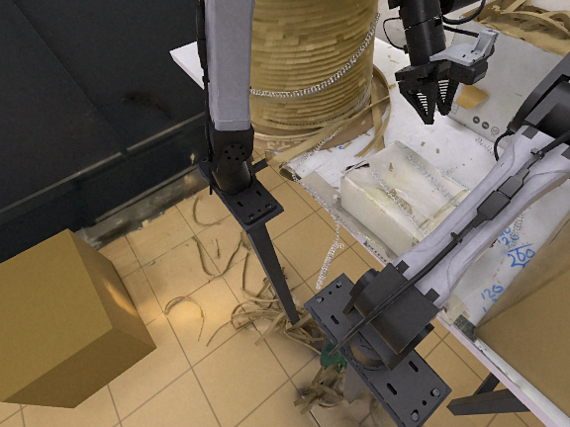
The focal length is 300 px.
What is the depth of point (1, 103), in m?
1.162
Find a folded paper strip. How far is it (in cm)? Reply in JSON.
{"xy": [365, 151], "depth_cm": 75.9}
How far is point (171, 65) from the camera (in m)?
1.483
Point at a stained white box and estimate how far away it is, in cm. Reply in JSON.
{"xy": [383, 223], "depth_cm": 55.9}
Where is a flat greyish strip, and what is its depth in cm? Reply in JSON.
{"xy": [343, 213], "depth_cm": 65.2}
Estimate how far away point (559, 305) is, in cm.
32.6
